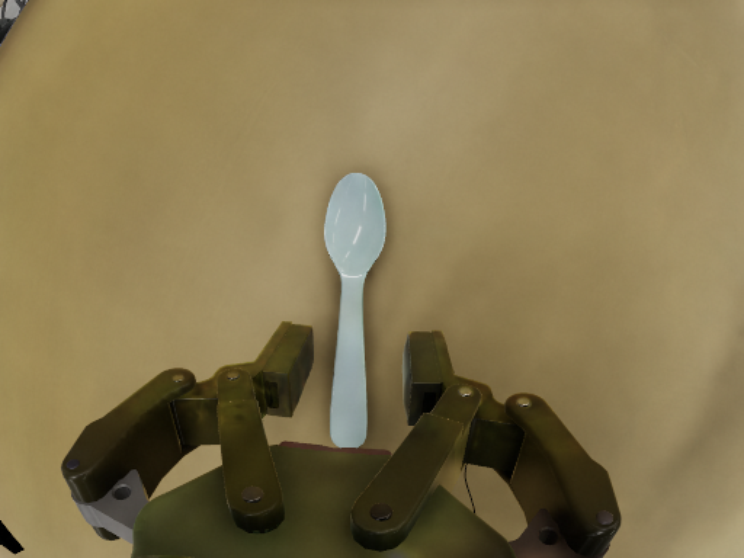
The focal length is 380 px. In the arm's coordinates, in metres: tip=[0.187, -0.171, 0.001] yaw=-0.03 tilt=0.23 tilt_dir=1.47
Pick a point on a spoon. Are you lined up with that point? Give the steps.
Spoon: pixel (345, 234)
Going straight down, the gripper lands at: (362, 333)
Error right in the picture ≈ -0.013 m
Error up in the picture ≈ 0.054 m
Picture right, in the arm's axes = (cos(yaw), sin(yaw)) = (cos(-0.03), sin(-0.03)) = (1.000, -0.030)
Picture up, in the arm's axes = (-sin(yaw), cos(yaw)) = (0.030, 1.000)
Move = error right * picture right + error up * picture up = -0.013 * (1.000, -0.030) + 0.054 * (0.030, 1.000) = (-0.011, 0.054) m
Goal = tip + move = (0.187, -0.171) + (-0.011, 0.054) = (0.176, -0.117) m
Distance to move = sqrt((-0.011)^2 + 0.054^2) = 0.055 m
Lined up (within 0.02 m)? 0.055 >= 0.02, so no
